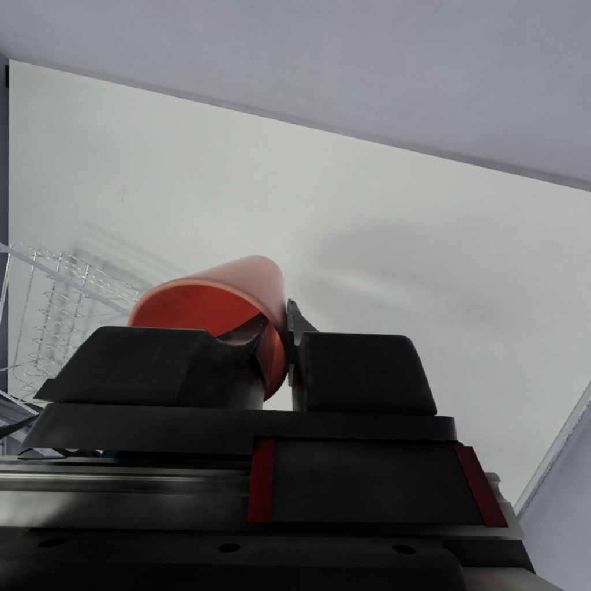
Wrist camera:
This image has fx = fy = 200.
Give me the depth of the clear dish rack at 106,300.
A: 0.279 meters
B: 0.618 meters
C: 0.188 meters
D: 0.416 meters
A
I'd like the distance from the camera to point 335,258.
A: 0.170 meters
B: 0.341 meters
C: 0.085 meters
B
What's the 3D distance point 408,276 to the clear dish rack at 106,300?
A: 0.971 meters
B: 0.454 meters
B
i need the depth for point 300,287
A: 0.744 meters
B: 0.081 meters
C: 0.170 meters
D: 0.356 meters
D
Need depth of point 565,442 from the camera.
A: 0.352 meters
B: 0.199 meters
A
